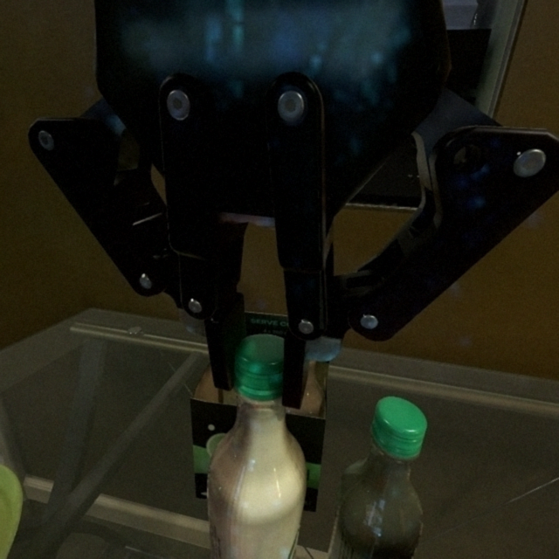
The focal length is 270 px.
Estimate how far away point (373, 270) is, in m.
0.095
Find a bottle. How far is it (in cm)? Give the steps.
Pixel: (272, 493)
Opposite edges: (207, 471), (306, 471)
Apparent span = 306 − 207 = 99 px
True span ≈ 4.6 cm
Distance from the camera = focal length × true span ÷ apparent span = 270 × 4.6 ÷ 99 = 12.5 cm
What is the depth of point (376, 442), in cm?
14.7
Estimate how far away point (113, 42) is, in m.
0.063
